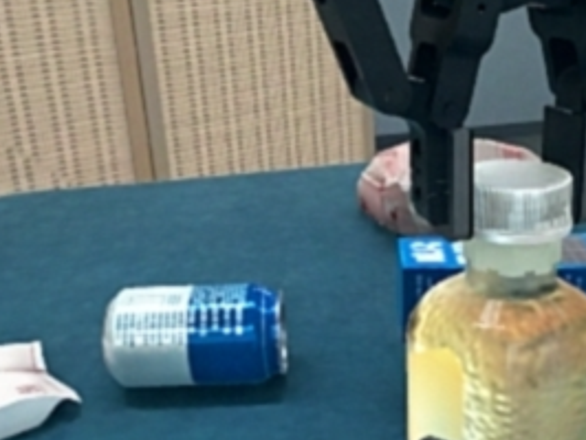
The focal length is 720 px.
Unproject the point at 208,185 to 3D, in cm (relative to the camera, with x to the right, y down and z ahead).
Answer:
(-11.1, -4.5, 93.8)

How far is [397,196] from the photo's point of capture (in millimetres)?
666

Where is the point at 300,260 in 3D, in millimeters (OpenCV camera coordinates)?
(6, 37, 678)

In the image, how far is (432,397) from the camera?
0.256 metres

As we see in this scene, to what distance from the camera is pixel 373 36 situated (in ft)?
0.670

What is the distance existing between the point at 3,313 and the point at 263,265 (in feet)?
0.759

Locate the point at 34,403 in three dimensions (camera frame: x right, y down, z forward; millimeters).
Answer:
(-158, 112, 439)

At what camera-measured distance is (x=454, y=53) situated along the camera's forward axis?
0.211 metres

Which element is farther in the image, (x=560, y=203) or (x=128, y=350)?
(x=128, y=350)

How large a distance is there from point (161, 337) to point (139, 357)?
1.9 cm

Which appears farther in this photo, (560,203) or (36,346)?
(36,346)

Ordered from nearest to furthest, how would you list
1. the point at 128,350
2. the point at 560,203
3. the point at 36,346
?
the point at 560,203
the point at 128,350
the point at 36,346

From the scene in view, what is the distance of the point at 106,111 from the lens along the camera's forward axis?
121.2cm

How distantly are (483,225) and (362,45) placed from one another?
2.79 inches

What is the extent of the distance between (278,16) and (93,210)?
0.642 metres

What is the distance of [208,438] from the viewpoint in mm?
429

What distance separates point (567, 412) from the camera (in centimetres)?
23.7

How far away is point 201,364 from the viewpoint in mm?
453

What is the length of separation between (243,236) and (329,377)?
28.8 cm

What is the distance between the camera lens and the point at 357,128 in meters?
1.527

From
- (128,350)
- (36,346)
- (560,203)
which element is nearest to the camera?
(560,203)

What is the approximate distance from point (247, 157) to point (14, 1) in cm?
50.5
